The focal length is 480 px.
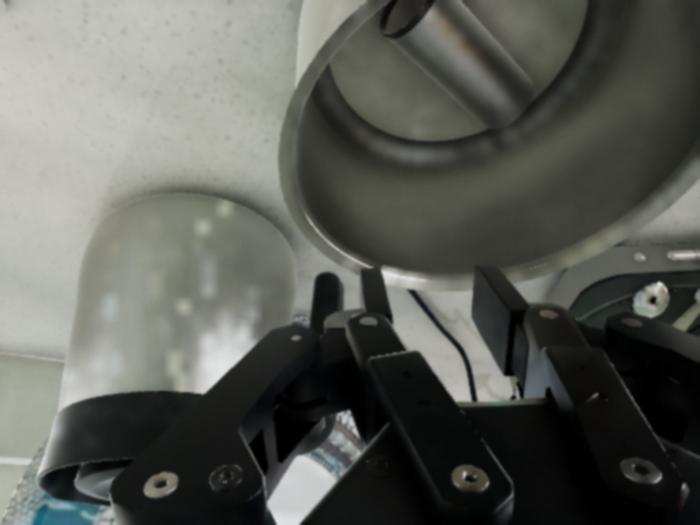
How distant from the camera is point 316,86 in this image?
0.263 m

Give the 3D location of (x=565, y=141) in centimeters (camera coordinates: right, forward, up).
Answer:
(12.0, 27.0, 6.7)

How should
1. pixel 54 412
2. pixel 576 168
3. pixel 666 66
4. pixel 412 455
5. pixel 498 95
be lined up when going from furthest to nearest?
pixel 54 412 > pixel 576 168 > pixel 498 95 > pixel 666 66 > pixel 412 455

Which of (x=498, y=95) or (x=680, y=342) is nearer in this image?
(x=680, y=342)

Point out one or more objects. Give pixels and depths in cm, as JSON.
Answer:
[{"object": "black power cord", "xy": [421, 302], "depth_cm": 45.4}]

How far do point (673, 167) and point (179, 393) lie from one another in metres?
0.258

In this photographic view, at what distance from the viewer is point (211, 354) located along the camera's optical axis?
27.5 centimetres

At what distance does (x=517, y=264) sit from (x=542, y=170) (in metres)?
0.060

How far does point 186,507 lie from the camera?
7.2 cm

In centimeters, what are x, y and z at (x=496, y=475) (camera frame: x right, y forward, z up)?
(2.1, 7.1, -3.1)

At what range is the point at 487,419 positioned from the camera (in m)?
0.092

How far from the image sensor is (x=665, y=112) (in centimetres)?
21.0

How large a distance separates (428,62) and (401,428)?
18.7cm

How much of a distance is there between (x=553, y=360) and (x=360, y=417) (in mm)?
50

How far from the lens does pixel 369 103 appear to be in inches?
10.89

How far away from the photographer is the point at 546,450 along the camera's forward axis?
8.4cm

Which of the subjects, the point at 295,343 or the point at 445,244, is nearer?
the point at 295,343

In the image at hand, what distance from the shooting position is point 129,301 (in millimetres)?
281
